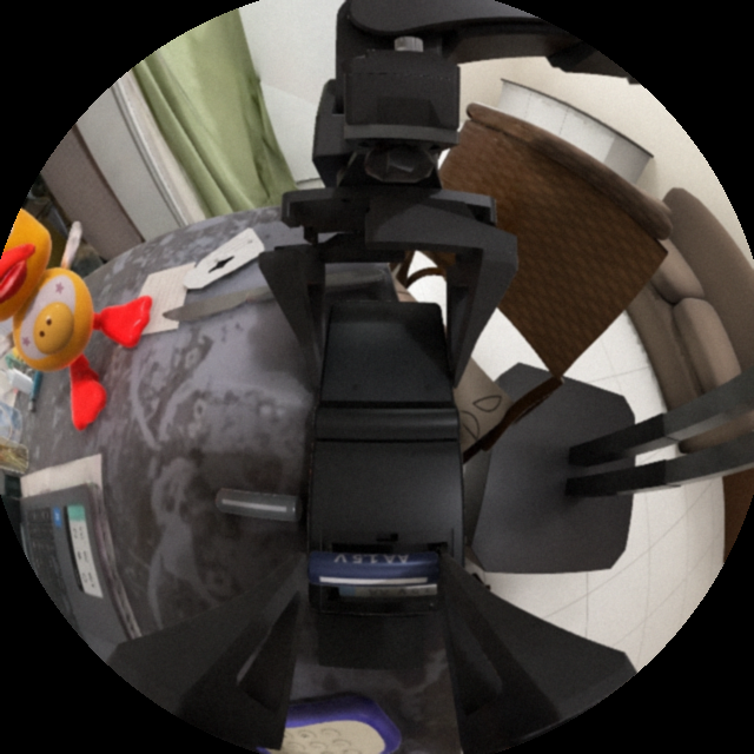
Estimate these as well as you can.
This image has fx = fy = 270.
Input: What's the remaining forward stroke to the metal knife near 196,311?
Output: 12.1cm along the approach axis.
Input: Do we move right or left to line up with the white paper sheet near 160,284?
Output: Left, judging by the image.
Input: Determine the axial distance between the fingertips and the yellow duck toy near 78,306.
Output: The yellow duck toy near 78,306 is 4.1cm ahead.
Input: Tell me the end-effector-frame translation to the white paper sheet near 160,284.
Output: You'd move 22.1cm to the left, 14.5cm up and 14.6cm forward.
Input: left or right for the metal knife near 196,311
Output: That's left.
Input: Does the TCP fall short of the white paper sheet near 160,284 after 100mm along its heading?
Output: yes
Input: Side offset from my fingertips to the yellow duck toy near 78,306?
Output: Probably 21.8cm to the left.
